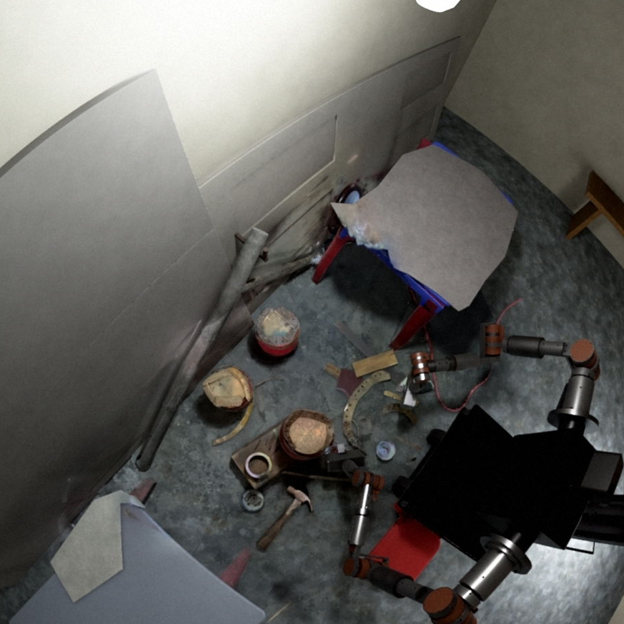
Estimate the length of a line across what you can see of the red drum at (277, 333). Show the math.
Real span ≈ 18.3 cm
Endpoints: (254, 330), (298, 336)
Apparent span = sqrt((298 - 254)^2 + (336 - 330)^2) = 44 px
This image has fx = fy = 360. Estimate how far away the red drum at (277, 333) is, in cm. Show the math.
Depth = focal length * real span / apparent span = 360 * 18.3 / 44 = 149.7 cm
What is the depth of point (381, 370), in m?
1.58
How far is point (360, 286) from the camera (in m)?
1.73
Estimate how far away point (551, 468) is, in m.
0.70
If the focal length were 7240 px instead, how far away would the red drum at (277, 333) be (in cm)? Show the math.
Depth = focal length * real span / apparent span = 7240 * 18.3 / 44 = 3011.2 cm
